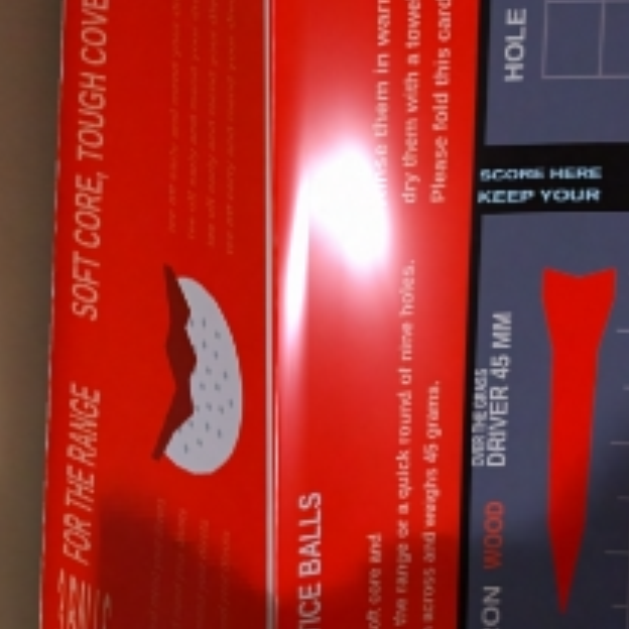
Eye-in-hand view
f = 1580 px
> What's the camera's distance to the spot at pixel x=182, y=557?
About 16.9 cm
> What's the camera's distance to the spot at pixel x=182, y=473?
About 16.9 cm
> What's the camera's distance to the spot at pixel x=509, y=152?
About 15.5 cm
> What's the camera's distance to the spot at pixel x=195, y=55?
About 16.2 cm
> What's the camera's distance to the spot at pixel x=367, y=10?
About 14.9 cm
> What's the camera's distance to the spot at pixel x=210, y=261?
About 16.2 cm
